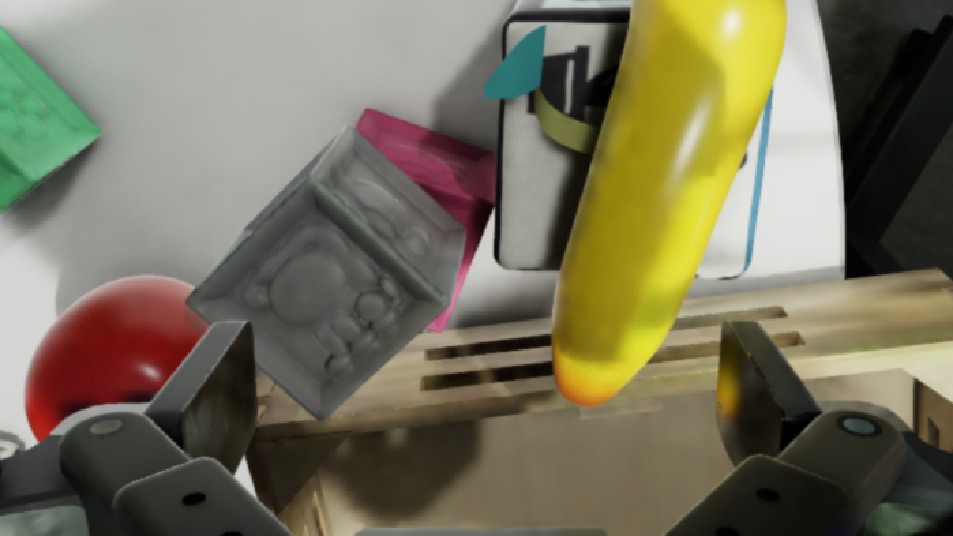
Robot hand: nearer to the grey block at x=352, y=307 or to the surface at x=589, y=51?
Nearer: the grey block at x=352, y=307

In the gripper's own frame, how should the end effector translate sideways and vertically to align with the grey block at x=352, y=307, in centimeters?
Move 3.9 cm left and 2.0 cm down.

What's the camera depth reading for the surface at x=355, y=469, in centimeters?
That's 38.7 cm.

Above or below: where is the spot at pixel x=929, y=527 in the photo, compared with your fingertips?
In the photo, the spot at pixel x=929, y=527 is below the fingertips.

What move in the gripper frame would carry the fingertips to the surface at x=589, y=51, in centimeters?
Go 2.8 cm right, 5.0 cm up and 8.8 cm forward.

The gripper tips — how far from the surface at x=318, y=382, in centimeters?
About 9.8 cm from the surface at x=318, y=382.

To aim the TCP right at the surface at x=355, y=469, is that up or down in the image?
Should be down.

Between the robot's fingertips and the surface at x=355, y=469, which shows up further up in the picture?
The robot's fingertips are further up in the picture.

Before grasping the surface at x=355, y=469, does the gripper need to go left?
Yes

